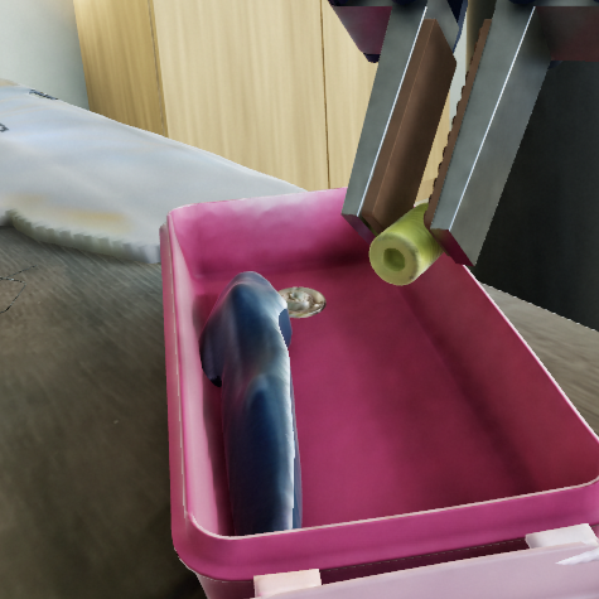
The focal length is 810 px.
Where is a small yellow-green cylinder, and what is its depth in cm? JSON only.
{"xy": [392, 261], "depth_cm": 18.5}
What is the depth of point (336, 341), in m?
0.248
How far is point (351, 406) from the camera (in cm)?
21.9
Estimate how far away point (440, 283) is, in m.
0.246
